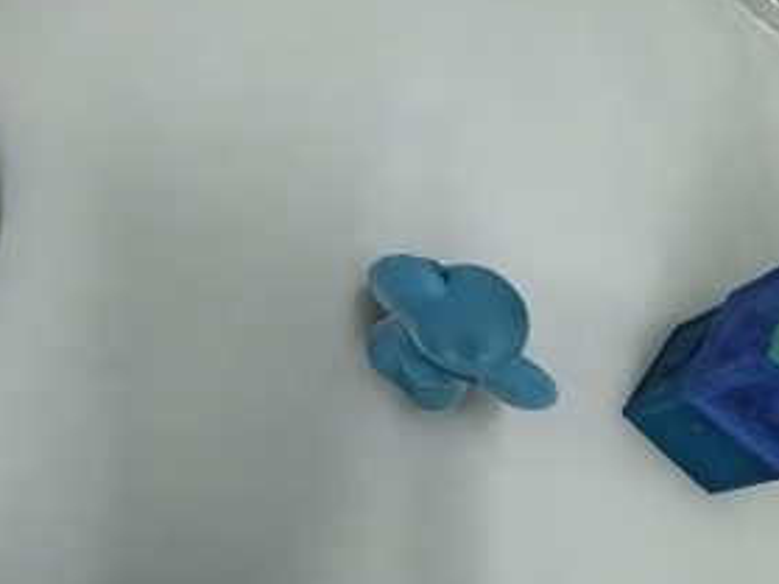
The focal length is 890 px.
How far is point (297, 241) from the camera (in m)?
0.364
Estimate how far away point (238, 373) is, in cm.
33.5
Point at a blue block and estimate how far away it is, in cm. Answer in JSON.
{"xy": [766, 423], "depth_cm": 32.6}
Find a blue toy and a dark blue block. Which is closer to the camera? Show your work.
Blue toy: at (442, 336), depth ≈ 28.7 cm
Dark blue block: at (710, 445), depth ≈ 36.3 cm
Compare the depths: 28.7 < 36.3
Answer: blue toy
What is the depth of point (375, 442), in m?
0.344
